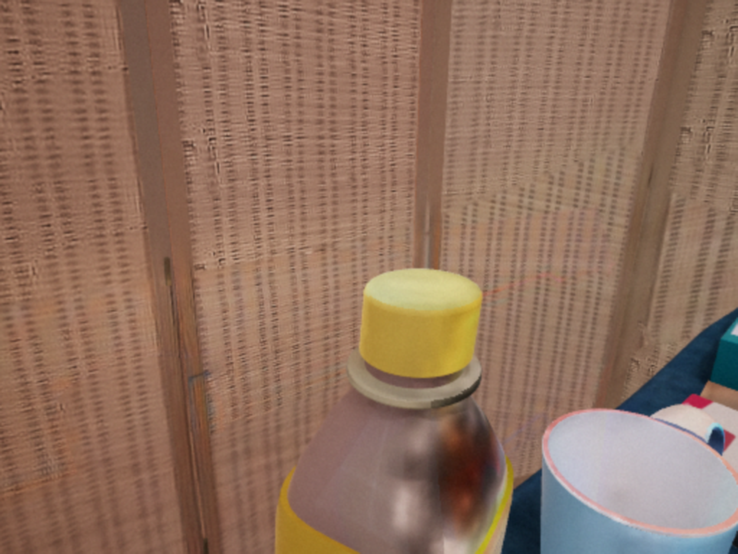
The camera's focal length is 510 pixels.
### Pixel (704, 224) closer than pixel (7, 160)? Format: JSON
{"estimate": false}

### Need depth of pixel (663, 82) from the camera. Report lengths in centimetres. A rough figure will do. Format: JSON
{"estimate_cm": 101}

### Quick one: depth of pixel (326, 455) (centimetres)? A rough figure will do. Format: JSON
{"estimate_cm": 13}

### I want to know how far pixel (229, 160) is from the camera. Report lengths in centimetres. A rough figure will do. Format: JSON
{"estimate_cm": 72}

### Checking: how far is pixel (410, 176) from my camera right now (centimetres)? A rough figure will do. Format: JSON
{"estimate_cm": 91}

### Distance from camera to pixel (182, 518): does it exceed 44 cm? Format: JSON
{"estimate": true}

